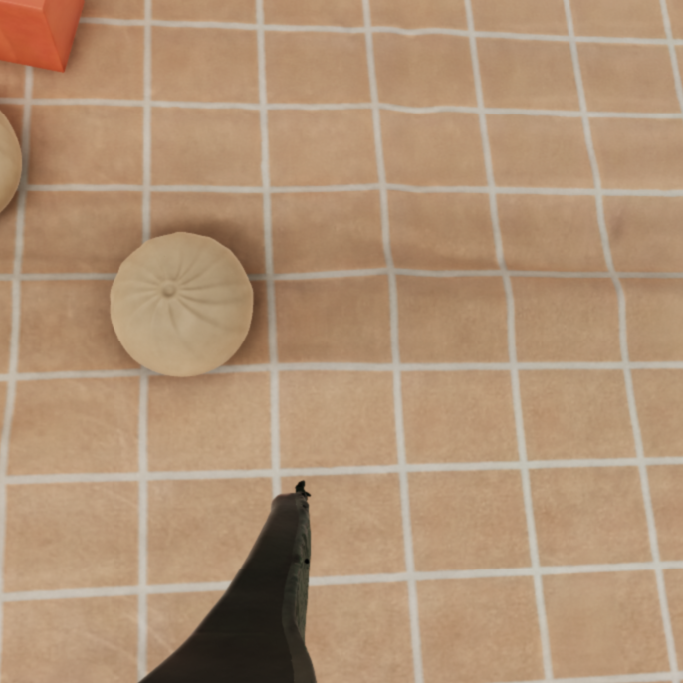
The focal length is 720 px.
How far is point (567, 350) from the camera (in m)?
0.29
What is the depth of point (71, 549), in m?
0.25
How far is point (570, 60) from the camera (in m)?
0.33
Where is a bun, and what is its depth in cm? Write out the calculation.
Position in the image: (178, 319)
Edge pixels: (181, 231), (181, 377)
Apparent size = 377 - 231 = 146 px
Real size ≈ 5.1 cm
Depth = focal length * real size / apparent size = 720 * 5.1 / 146 = 25.2 cm
